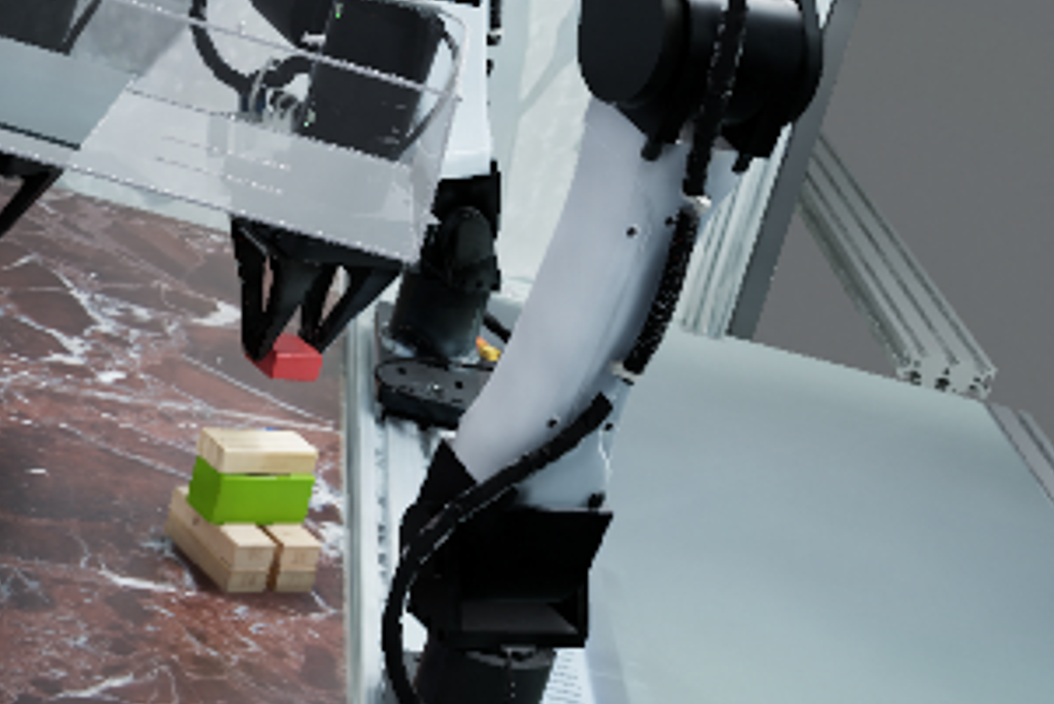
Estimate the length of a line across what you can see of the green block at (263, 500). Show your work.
Physical span ≈ 6.6 cm
Edges: (189, 487), (307, 509)
Span in pixels = √((307 - 189)² + (509 - 487)²) = 120 px
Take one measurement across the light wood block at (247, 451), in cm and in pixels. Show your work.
Physical span ≈ 6.6 cm
Edges: (196, 449), (318, 454)
Span in pixels = √((318 - 196)² + (454 - 449)²) = 122 px
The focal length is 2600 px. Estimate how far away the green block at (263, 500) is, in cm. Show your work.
Distance from the camera = focal length · physical span / span in pixels = 2600 · 6.6 / 120 = 143.0 cm
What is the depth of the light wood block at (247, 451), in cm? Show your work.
Distance from the camera = focal length · physical span / span in pixels = 2600 · 6.6 / 122 = 140.7 cm
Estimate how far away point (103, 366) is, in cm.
167.7
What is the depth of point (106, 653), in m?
1.302
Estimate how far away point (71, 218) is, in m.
1.947
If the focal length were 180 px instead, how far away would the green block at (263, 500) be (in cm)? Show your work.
Distance from the camera = focal length · physical span / span in pixels = 180 · 6.6 / 120 = 9.9 cm
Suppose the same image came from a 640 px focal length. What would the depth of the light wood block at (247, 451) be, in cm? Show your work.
Distance from the camera = focal length · physical span / span in pixels = 640 · 6.6 / 122 = 34.6 cm
